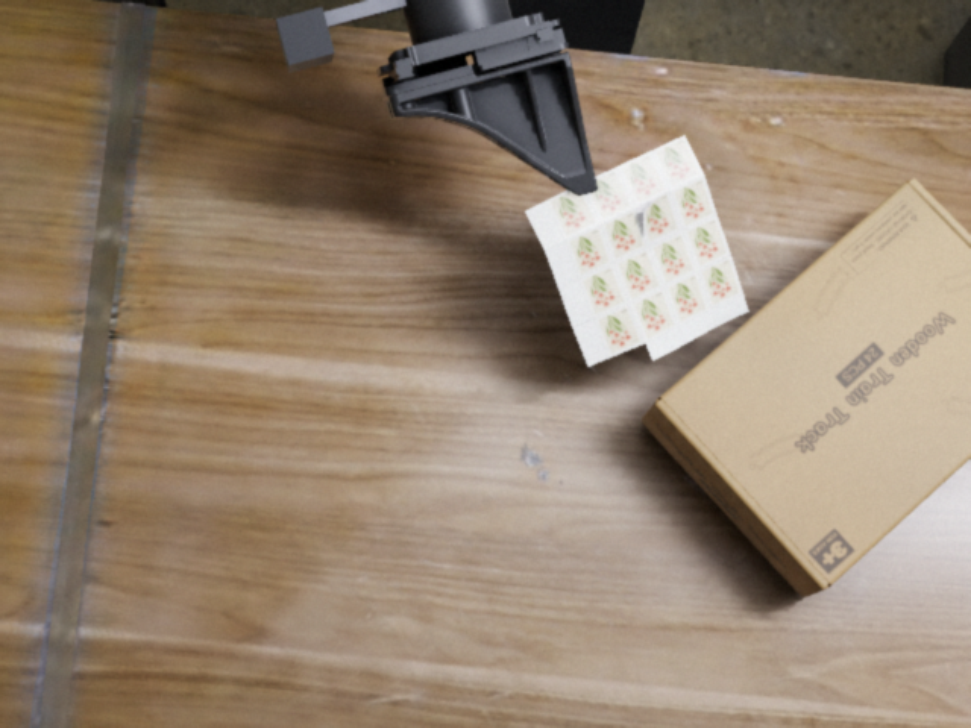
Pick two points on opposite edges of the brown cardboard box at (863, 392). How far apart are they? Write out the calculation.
True span ≈ 14.3 cm
Endpoints: (775, 295), (945, 482)
Span in the image = √((945 − 775)² + (482 − 295)²) = 253 px
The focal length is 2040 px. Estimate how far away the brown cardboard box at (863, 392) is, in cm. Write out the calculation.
Depth = focal length × true span ÷ span in the image = 2040 × 14.3 ÷ 253 = 115.3 cm
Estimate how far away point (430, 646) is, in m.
1.200
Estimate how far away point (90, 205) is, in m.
1.249
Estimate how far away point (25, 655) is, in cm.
119.2
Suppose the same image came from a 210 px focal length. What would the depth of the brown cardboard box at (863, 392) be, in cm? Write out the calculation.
Depth = focal length × true span ÷ span in the image = 210 × 14.3 ÷ 253 = 11.9 cm
